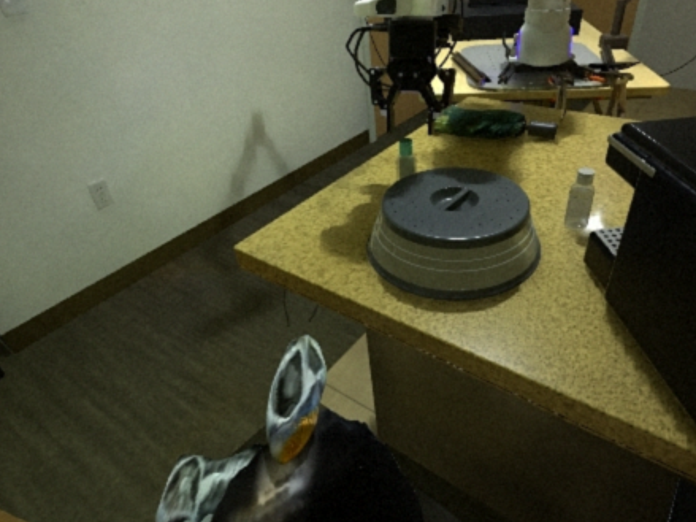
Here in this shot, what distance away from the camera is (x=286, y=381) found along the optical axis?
0.598m

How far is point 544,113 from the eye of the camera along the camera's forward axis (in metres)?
1.119

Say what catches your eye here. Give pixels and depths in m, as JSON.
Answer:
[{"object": "grey microwave plate cover", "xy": [439, 230], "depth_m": 0.605}, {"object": "green folded umbrella", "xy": [466, 124], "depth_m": 1.020}, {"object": "small translucent bottle", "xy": [577, 210], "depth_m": 0.689}]

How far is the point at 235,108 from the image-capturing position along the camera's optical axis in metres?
2.324

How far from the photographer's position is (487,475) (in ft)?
3.762

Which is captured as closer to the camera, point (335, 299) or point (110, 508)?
point (335, 299)

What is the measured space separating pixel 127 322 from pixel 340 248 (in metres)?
1.549

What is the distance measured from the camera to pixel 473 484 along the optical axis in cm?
121.4

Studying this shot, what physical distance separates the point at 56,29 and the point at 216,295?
43.72 inches

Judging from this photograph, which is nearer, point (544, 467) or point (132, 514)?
point (544, 467)

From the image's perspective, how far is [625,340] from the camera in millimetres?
529

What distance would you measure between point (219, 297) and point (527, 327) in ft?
5.504

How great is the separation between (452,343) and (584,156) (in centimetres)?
59.3

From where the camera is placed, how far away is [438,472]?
129.6 cm

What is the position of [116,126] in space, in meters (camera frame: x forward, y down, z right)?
(1.924, -0.536, -0.912)

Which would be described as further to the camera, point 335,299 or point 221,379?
point 221,379

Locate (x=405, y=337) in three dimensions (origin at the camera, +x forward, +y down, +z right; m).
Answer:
(0.607, 0.099, 0.076)

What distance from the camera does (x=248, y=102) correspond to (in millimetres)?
2369
